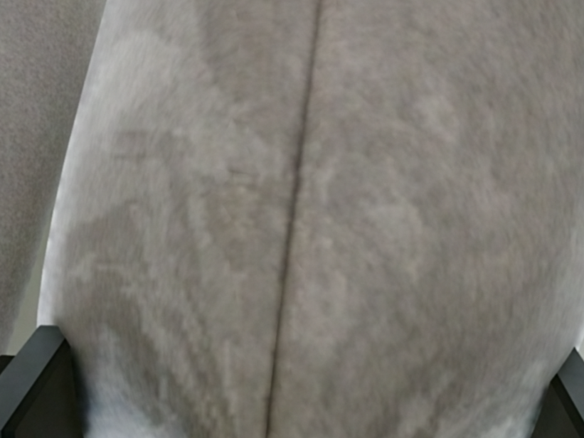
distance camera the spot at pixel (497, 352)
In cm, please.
Maybe 10.4 centimeters.
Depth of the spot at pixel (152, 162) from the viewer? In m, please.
Around 0.106 meters.
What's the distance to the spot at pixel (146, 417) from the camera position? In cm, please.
10.9 centimeters, roughly.
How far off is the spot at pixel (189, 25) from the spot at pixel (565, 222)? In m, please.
It comes to 0.051 meters.
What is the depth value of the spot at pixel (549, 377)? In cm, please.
Depth: 13.0 centimeters.
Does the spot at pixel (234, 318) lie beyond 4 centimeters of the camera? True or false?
True
